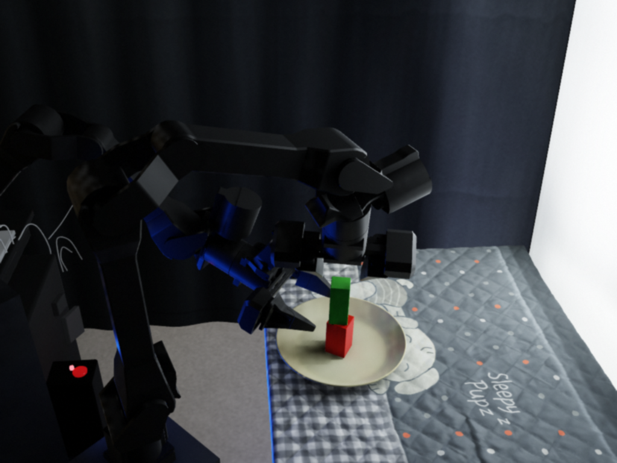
Q1. So how far away from us is the green block seen at (339,295) in this picture? Use cm. Answer in JSON.
A1. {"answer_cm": 92.2}

Q2. Estimate, in the real 3D scene, the distance from the green block seen at (339,295) to the surface at (226,271). Use cm. Answer in JSON.
A2. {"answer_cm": 18.1}

Q3. What is the distance between the surface at (11,266) and the red block seen at (338,340), measured point to point? Use cm. Answer in JSON.
A3. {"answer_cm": 84.6}

Q4. Is the red block seen at (338,340) further away from the camera than the surface at (47,280)? Answer in JSON.
A4. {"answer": false}

Q5. What's nearer the camera in this picture, the surface at (226,271) or the surface at (290,448)? Answer in JSON.
A5. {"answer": "surface at (290,448)"}

Q6. Camera-to-surface at (43,108) range? Use cm. Answer in JSON.
A6. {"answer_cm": 91.2}

Q7. Estimate depth: the surface at (11,266). Use cm. Answer in JSON.
A7. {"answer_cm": 143.0}

Q8. How far away does the surface at (289,323) sit from the point where this was shot? Use cm. Answer in JSON.
A8. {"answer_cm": 93.8}

